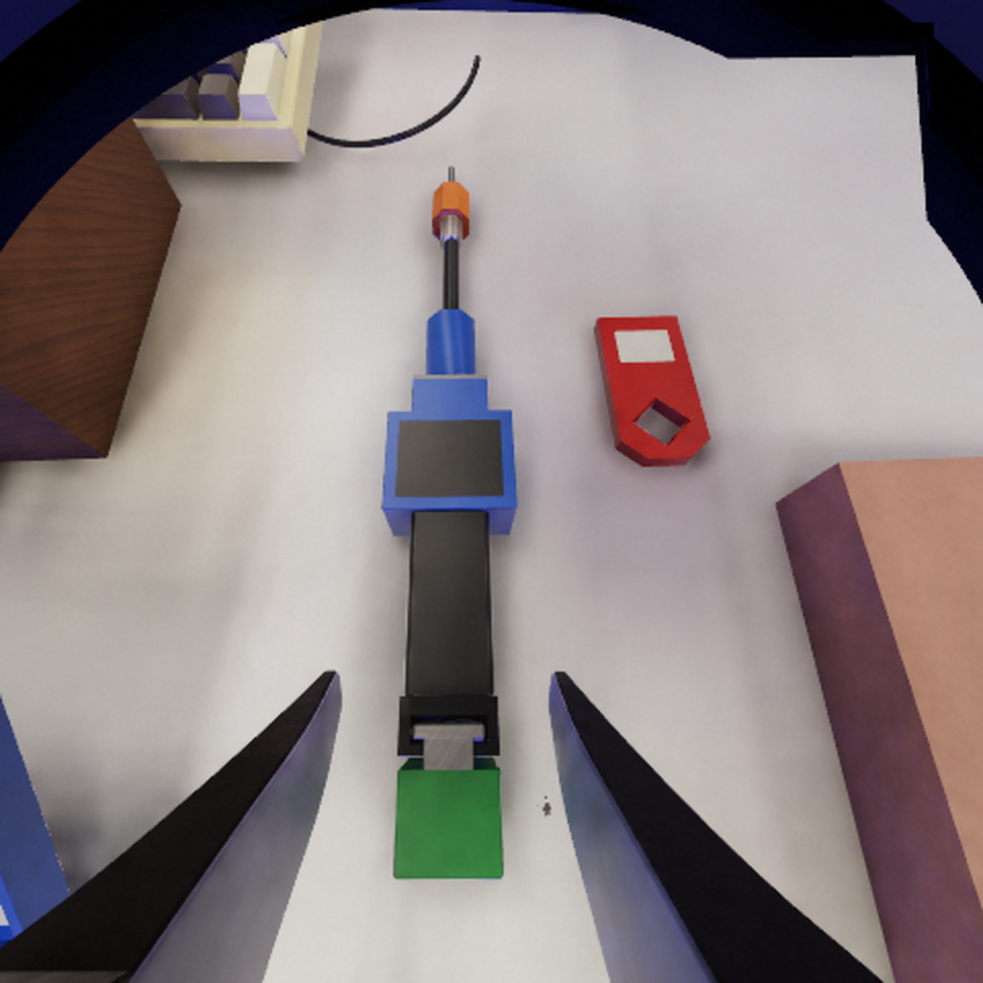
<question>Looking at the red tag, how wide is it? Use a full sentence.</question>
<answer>The red tag measures 3.6 centimeters across.</answer>
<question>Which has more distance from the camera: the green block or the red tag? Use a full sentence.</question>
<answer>Measured from the camera, the farther of the red tag and the green block is the red tag.</answer>
